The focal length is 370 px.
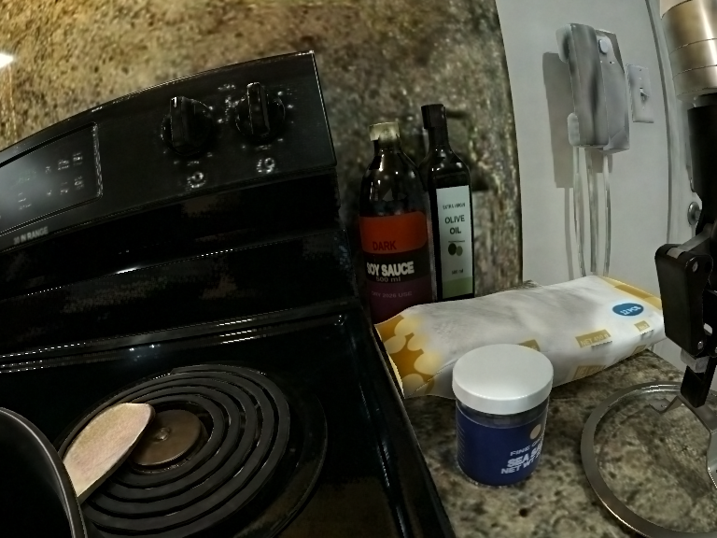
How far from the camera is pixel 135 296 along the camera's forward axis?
0.371m

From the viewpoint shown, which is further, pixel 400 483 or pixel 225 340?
pixel 225 340

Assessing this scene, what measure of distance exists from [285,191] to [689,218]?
87.9cm

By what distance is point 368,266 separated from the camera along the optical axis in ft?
1.298

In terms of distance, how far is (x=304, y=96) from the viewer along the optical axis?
1.128 ft

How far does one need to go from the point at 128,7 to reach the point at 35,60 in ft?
0.563

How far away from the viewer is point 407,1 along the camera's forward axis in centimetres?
40.1

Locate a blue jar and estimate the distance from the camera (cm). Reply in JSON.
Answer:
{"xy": [490, 440], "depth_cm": 20.0}

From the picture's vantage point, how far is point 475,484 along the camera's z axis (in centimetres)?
22.0

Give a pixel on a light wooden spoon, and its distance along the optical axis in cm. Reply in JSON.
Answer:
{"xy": [132, 420], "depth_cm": 22.1}

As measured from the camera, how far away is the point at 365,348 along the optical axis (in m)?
0.308

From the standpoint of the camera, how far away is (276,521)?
154 millimetres

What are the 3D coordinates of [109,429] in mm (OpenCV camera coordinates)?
(-182, 117, 212)

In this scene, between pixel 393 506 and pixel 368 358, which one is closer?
pixel 393 506

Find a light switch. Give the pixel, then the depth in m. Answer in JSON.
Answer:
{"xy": [638, 75], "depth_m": 0.512}

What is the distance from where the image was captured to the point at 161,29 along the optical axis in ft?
1.209

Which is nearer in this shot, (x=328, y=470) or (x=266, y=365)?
(x=328, y=470)

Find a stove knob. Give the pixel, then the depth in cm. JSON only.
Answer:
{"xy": [257, 115], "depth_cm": 31.0}

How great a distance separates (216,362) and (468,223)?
1.025ft

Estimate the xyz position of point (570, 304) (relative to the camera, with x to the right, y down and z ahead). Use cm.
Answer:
(21.4, 3.5, 33.2)

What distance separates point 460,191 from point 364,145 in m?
0.136
